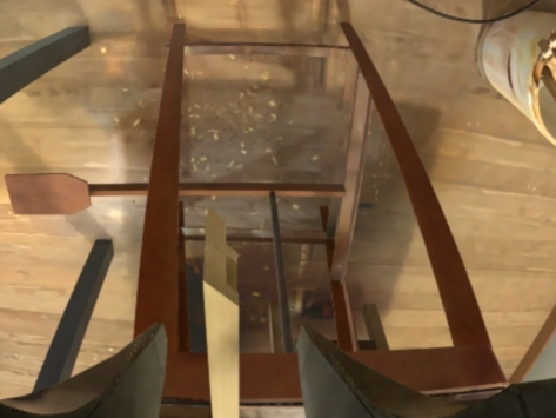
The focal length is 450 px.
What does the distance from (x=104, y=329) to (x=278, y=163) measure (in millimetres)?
863

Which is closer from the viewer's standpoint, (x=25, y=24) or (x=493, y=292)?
(x=25, y=24)

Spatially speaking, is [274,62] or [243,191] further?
[274,62]

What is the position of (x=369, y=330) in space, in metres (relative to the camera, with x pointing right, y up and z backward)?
(0.297, -0.384, -1.393)

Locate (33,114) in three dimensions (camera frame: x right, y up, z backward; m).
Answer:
(-0.646, 0.262, -1.068)

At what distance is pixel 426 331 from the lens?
1576 millimetres

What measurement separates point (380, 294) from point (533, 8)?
39.55 inches

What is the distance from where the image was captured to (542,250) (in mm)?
1419

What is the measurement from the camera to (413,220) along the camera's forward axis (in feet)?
4.333

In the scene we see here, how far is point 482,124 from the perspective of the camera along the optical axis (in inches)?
46.10

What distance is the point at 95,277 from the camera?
44.13 inches

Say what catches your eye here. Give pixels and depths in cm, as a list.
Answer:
- reddish foot pedal (65, 197): 74.5 cm
- pale wood strip (223, 406): 16.1 cm

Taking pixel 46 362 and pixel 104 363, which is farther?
pixel 46 362

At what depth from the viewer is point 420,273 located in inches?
56.26

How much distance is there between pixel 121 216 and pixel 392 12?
0.913 meters

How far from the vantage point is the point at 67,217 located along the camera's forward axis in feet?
4.054

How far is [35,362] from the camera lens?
155.6 centimetres

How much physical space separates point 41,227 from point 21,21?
620mm
